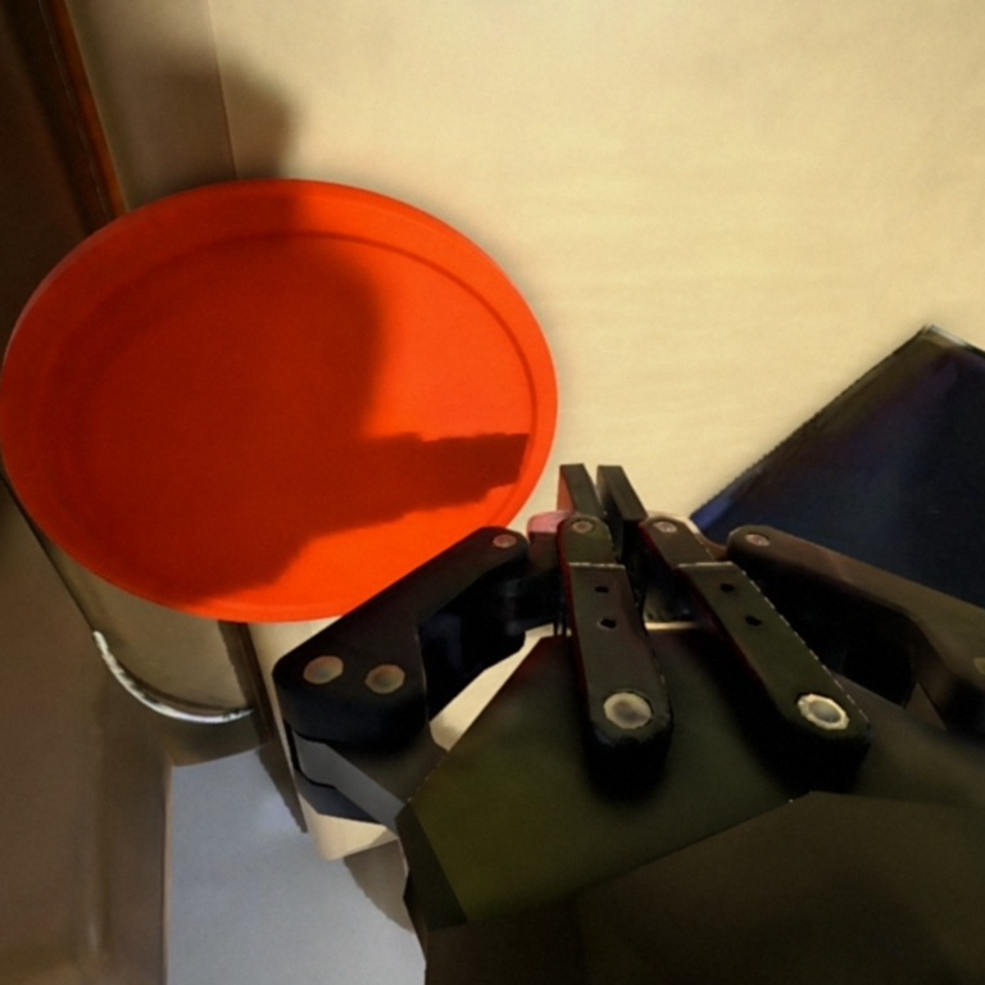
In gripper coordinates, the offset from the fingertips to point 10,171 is 0.177 metres left, 0.088 metres up and 0.049 metres forward.
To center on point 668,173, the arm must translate right.
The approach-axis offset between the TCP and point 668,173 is 0.026 metres.
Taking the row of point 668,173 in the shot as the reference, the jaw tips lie below it.
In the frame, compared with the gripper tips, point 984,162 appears higher.
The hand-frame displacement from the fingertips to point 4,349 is 0.207 metres left, 0.032 metres up and 0.058 metres forward.
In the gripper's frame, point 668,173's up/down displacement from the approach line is 0.087 metres up.
